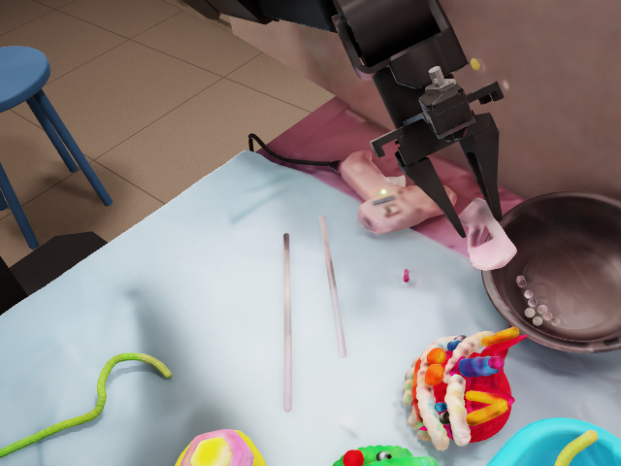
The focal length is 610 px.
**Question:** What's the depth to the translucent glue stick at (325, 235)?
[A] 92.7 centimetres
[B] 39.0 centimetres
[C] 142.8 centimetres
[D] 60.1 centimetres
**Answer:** D

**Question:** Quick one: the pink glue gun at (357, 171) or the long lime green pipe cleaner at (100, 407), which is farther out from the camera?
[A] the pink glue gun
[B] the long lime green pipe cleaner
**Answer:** A

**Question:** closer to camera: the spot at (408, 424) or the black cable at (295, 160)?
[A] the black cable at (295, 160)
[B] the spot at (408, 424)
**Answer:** B

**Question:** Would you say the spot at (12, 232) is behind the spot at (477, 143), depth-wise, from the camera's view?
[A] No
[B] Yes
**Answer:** B

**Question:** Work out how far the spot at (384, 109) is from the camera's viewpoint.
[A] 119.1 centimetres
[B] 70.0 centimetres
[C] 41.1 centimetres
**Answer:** B

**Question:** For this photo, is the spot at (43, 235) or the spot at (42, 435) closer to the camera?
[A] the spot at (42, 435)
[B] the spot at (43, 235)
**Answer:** A

